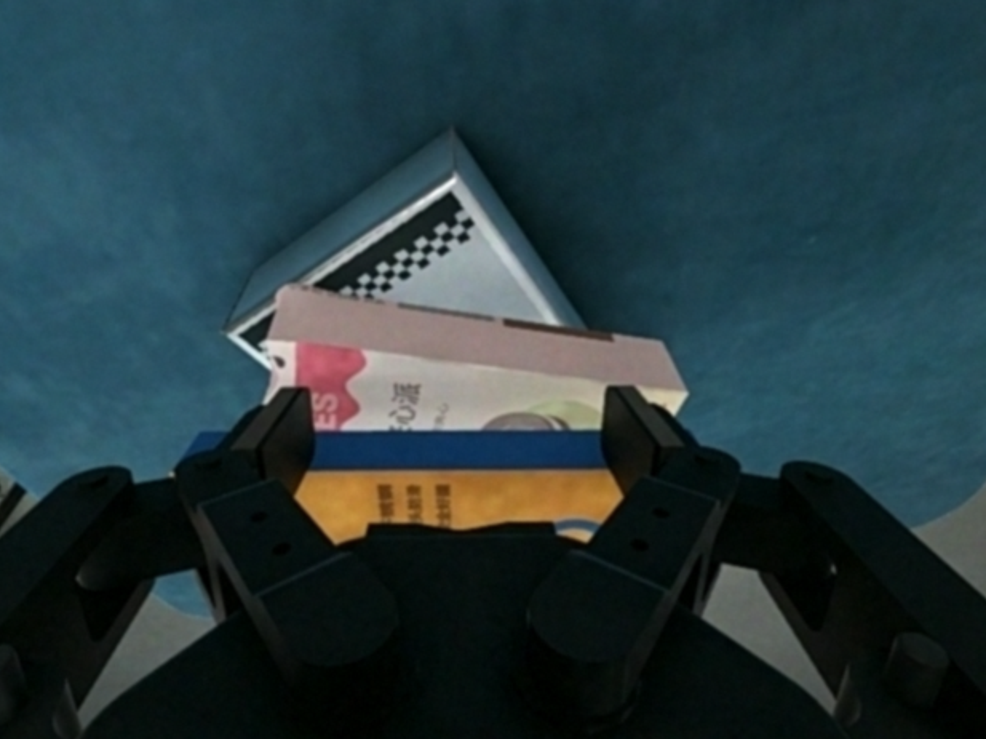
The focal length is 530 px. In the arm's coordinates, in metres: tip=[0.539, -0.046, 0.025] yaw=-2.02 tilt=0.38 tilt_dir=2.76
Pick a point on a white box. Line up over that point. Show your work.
White box: pixel (424, 242)
Where the gripper would land: (452, 272)
Gap right in the picture ≈ -0.011 m
Gap up in the picture ≈ 0.014 m
Picture right, in the arm's axes = (cos(yaw), sin(yaw)) = (cos(-2.02), sin(-2.02)) = (-0.434, -0.901)
Picture up, in the arm's axes = (-sin(yaw), cos(yaw)) = (0.901, -0.434)
Move = gap right × picture right + gap up × picture up = -0.011 × (-0.434, -0.901) + 0.014 × (0.901, -0.434) = (0.017, 0.004) m
Goal = tip + move = (0.539, -0.046) + (0.017, 0.004) = (0.556, -0.042) m
Distance to move = √(0.017² + 0.004²) = 0.017 m
Lined up to begin with (within 0.02 m)? 0.017 < 0.02, so yes
